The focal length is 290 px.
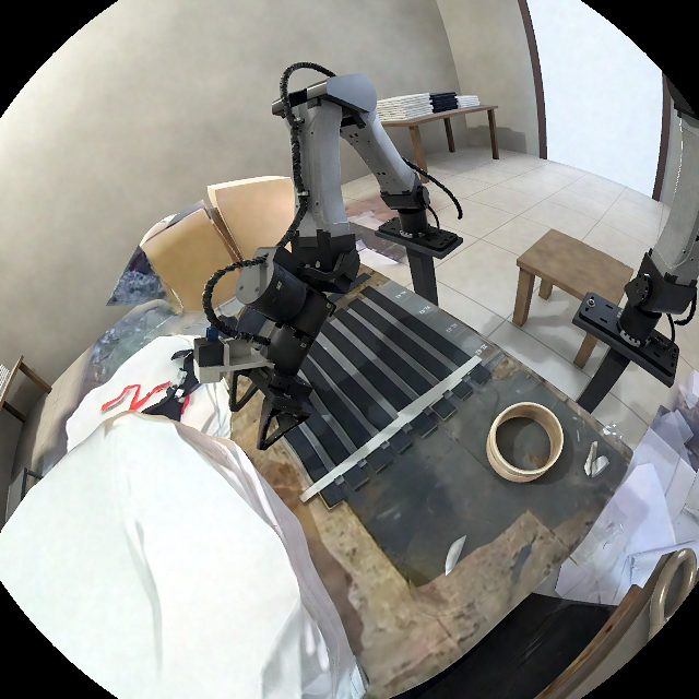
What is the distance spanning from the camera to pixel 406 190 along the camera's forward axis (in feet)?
1.577

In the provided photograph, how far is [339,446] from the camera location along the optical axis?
1.200 ft

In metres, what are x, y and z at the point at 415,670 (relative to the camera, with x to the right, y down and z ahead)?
(0.070, 0.341, 0.163)

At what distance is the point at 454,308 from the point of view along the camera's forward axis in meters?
1.003

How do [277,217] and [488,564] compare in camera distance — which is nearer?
[488,564]

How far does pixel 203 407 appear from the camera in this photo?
1.446 feet

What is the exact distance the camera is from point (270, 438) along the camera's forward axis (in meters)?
0.339

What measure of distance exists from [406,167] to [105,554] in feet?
2.375

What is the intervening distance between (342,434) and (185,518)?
23.2 cm

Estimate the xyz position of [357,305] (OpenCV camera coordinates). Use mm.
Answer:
(15, -82, 531)

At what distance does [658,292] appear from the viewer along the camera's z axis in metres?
0.199

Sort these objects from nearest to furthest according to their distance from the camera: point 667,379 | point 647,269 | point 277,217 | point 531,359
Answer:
point 647,269 → point 667,379 → point 531,359 → point 277,217

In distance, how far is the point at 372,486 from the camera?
0.324 m

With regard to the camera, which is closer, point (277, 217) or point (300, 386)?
point (300, 386)

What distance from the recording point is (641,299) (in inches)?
9.12

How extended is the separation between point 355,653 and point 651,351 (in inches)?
22.38

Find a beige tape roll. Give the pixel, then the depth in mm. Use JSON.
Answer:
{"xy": [532, 473], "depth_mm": 241}

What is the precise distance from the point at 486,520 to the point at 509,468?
0.067 meters
